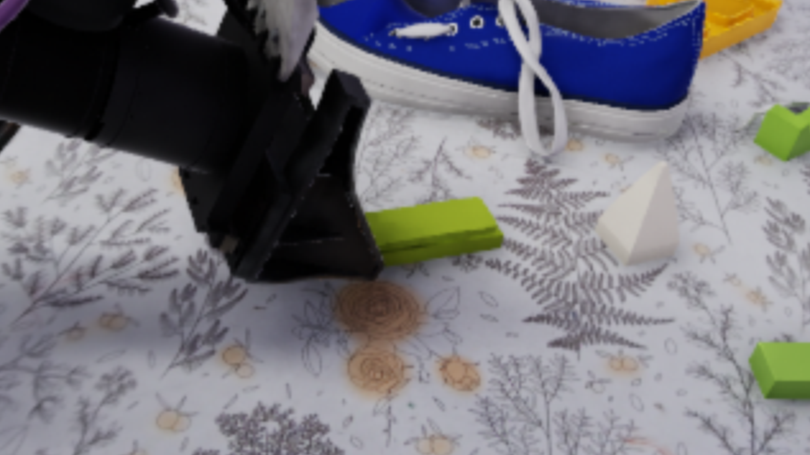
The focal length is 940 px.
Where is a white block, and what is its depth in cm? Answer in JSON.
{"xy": [634, 221], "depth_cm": 49.2}
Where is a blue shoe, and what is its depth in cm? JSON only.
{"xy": [402, 31], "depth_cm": 58.8}
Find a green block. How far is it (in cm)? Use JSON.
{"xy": [770, 369], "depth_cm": 43.8}
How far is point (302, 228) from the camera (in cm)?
42.8
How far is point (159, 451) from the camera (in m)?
0.403
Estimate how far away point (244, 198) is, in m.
0.422
